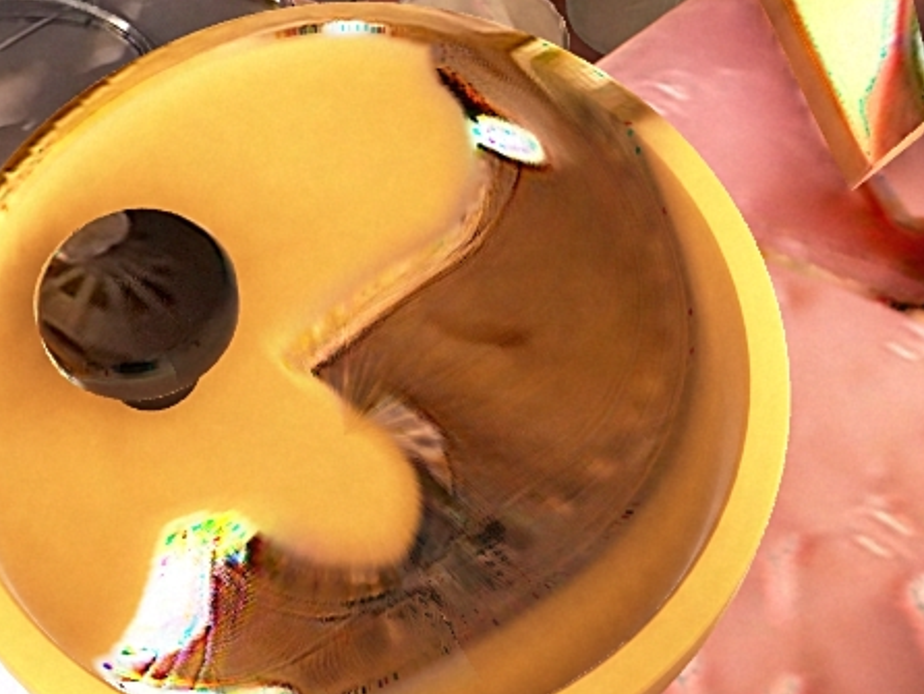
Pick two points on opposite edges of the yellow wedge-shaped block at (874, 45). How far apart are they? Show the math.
Real size ≈ 4.6 cm
Edges: (793, 73), (919, 31)
Apparent size = sqrt((919 - 793)^2 + (73 - 31)^2) = 133 px
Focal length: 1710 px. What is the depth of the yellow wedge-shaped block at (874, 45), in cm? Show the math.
Depth = focal length * real size / apparent size = 1710 * 4.6 / 133 = 59.1 cm
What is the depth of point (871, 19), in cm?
62.8
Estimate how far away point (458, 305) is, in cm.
58.0
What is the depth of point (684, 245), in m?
0.533
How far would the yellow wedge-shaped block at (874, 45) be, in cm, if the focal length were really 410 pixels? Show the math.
Depth = focal length * real size / apparent size = 410 * 4.6 / 133 = 14.2 cm
